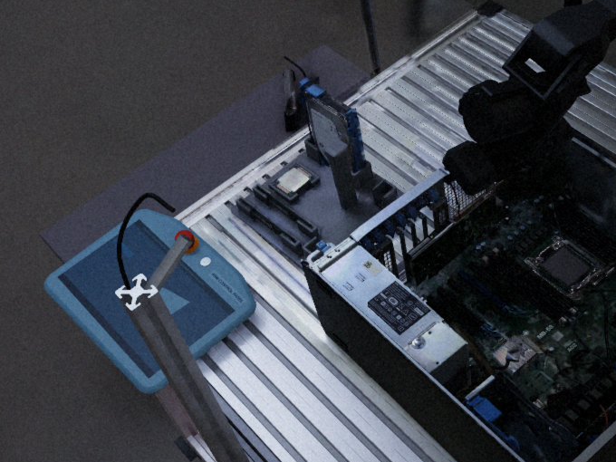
Seen from the camera, which is farther off, the cylinder seen at (291, 81) or point (331, 21)? Reply in plain English. -> That would be point (331, 21).
The cpu chip seen at (296, 179) is how far from the camera (feet)? Reply in plain English. -> Approximately 4.9 feet.
How far away does point (475, 235) sit from the point where this was shot (feet)? Reply in plain English. -> 4.1 feet, roughly.
What is the distance between the camera and point (510, 110) (feet)? Reply in plain English. -> About 3.3 feet from the camera.
How far is the cpu chip seen at (296, 179) located from the cylinder seen at (291, 81) (feet)? Reply in plain English. -> The distance is about 2.1 feet.
